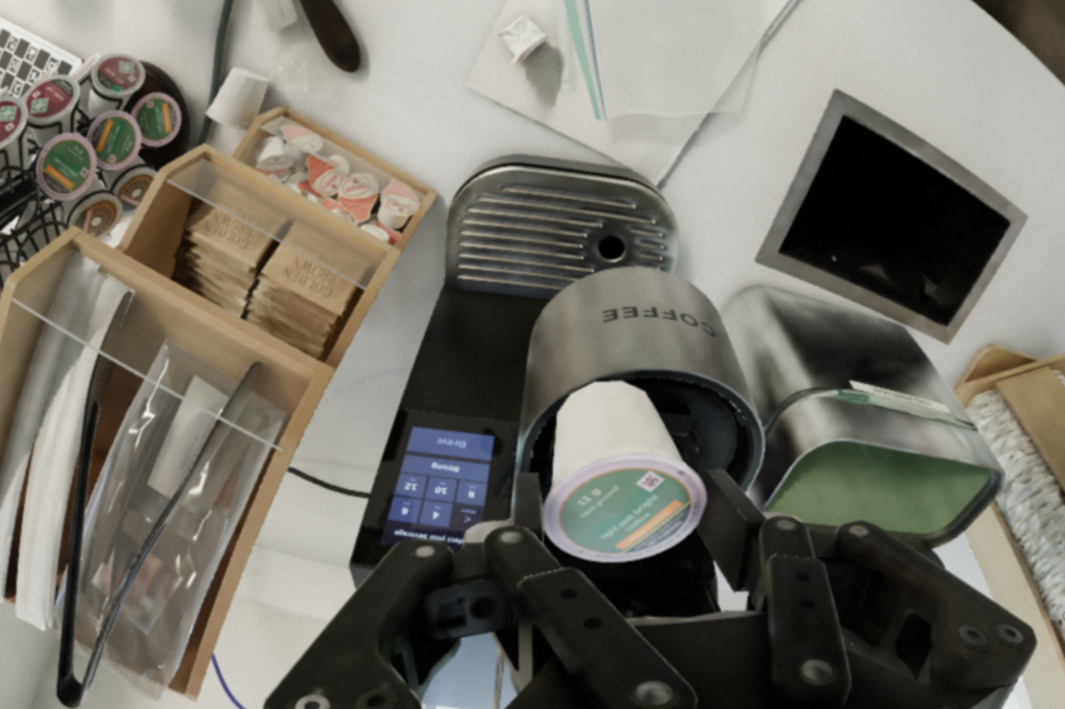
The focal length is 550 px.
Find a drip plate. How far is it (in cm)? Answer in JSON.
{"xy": [579, 230], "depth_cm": 43.1}
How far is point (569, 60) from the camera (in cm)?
36.5
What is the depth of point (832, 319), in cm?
47.1
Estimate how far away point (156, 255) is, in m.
0.308
